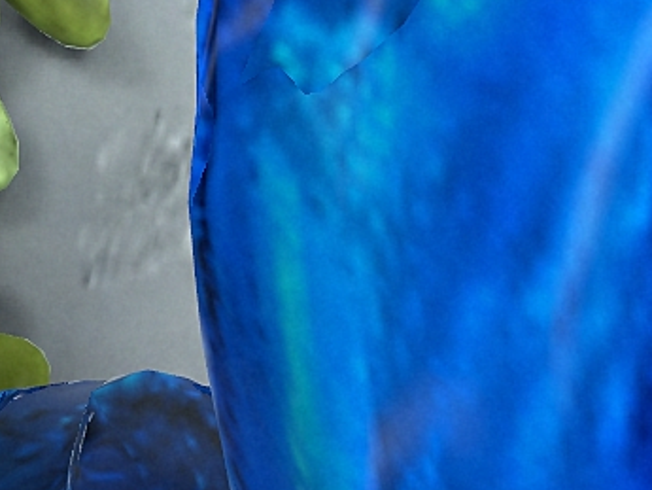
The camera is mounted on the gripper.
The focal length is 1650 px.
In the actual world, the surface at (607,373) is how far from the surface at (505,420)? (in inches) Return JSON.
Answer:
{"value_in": 0.3}
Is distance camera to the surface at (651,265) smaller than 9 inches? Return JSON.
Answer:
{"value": true}
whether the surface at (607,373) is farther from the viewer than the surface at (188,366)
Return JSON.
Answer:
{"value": false}
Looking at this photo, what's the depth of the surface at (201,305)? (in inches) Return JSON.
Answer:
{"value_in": 4.7}
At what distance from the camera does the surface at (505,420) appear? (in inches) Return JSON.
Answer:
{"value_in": 4.3}
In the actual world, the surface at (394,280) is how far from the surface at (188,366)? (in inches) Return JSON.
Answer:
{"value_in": 8.0}
